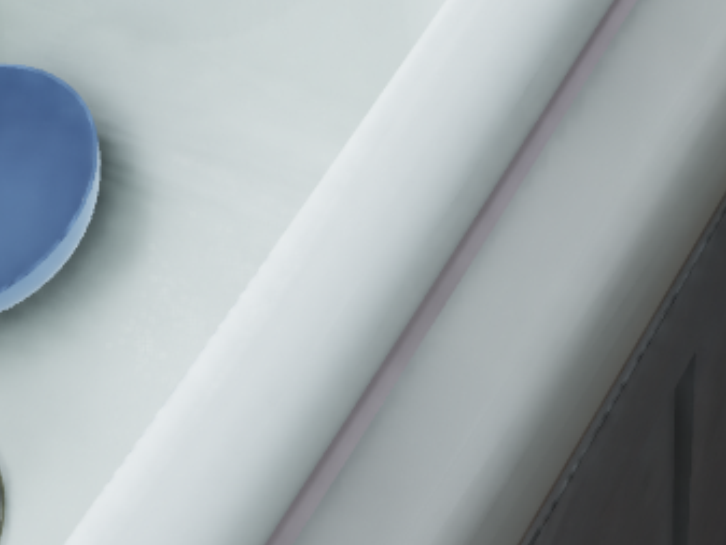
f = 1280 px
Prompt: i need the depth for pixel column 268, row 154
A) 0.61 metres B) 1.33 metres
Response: A) 0.61 metres

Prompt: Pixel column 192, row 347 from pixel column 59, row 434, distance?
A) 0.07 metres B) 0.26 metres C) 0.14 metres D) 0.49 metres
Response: A) 0.07 metres

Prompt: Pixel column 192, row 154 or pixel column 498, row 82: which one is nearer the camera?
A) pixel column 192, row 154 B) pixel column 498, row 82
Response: B) pixel column 498, row 82

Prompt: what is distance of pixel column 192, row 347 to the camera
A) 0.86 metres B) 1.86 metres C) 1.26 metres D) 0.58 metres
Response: D) 0.58 metres

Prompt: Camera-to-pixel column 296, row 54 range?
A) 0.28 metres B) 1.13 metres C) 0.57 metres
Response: C) 0.57 metres

